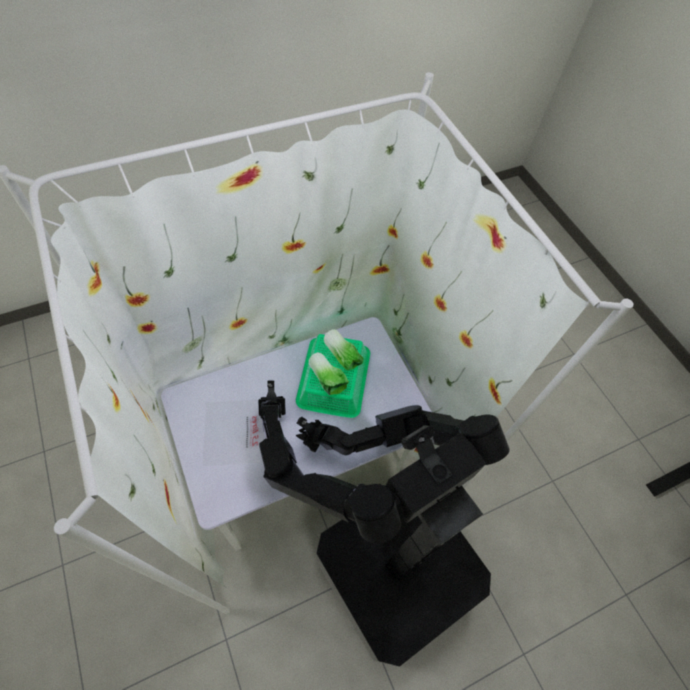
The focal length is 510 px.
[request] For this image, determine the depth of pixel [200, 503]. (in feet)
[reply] 6.1
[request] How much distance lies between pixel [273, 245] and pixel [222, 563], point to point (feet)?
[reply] 5.4
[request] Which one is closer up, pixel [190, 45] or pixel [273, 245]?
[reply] pixel [273, 245]
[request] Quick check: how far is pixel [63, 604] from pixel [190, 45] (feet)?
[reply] 8.3
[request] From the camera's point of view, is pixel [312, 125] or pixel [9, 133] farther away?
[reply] pixel [312, 125]
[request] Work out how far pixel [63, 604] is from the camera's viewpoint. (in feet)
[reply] 7.6
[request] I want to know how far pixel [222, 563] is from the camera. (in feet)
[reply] 8.0
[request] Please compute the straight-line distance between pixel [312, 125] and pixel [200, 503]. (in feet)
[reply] 6.7
